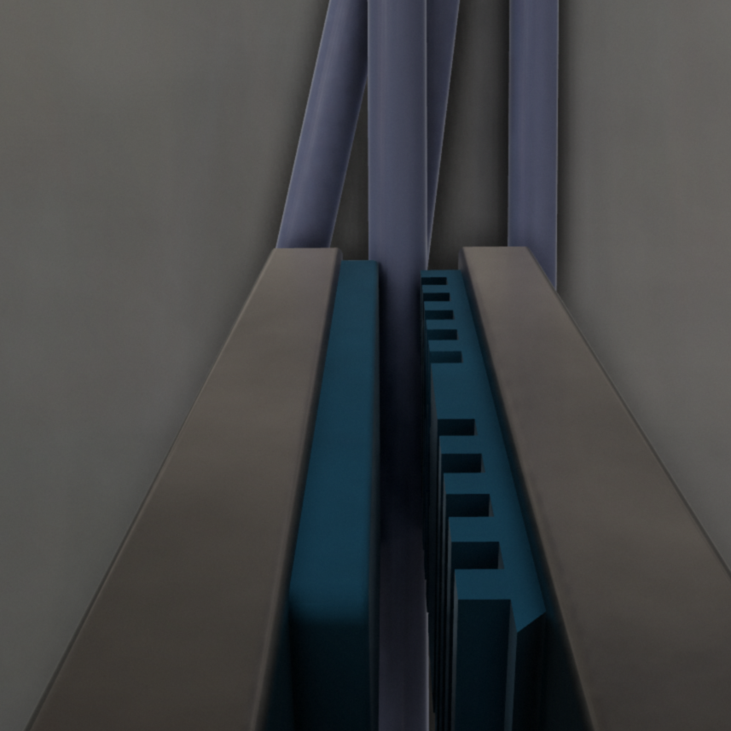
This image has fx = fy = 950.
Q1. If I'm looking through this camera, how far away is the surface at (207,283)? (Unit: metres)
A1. 0.099 metres

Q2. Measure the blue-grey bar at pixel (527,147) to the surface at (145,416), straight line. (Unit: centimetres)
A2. 4.7 centimetres

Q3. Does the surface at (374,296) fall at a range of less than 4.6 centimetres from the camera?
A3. no

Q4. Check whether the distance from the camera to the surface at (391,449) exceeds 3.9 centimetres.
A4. yes

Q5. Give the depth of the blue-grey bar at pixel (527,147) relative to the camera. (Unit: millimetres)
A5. 93 millimetres

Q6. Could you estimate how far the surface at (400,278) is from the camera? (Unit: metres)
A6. 0.077 metres

